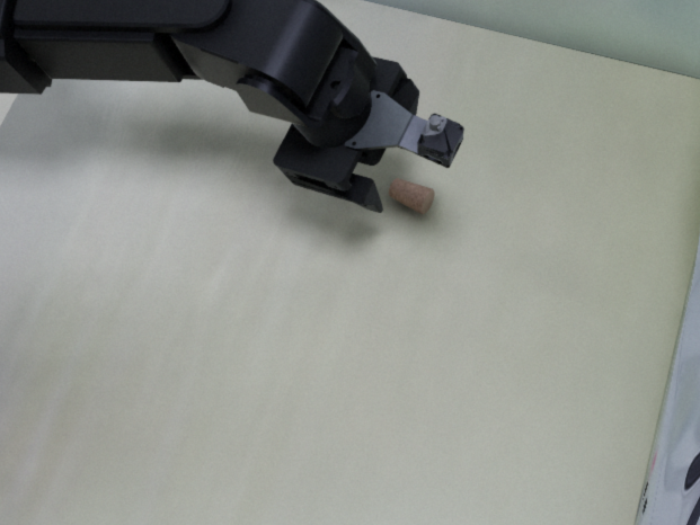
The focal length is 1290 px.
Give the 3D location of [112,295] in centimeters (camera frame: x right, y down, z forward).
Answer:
(-19.1, 2.7, 104.0)

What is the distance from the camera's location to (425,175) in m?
1.08

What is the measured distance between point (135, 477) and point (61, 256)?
0.669 ft

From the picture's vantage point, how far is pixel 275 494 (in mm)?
955

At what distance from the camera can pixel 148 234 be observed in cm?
106.5

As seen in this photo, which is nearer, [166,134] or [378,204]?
[378,204]

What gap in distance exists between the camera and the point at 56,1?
0.87 m

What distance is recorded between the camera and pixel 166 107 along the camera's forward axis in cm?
112.4

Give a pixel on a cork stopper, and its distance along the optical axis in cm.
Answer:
[401,192], 105.1 cm

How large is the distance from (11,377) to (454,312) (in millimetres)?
349

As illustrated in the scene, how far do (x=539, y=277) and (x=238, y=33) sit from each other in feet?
1.09

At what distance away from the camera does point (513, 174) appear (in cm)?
107.3

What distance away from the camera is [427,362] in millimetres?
997

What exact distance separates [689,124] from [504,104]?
0.520 feet

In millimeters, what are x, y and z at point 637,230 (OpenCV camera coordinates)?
(234, -26, 1041)

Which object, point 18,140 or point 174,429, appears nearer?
point 174,429

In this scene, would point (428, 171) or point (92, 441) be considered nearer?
point (92, 441)

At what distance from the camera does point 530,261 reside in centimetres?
103.3
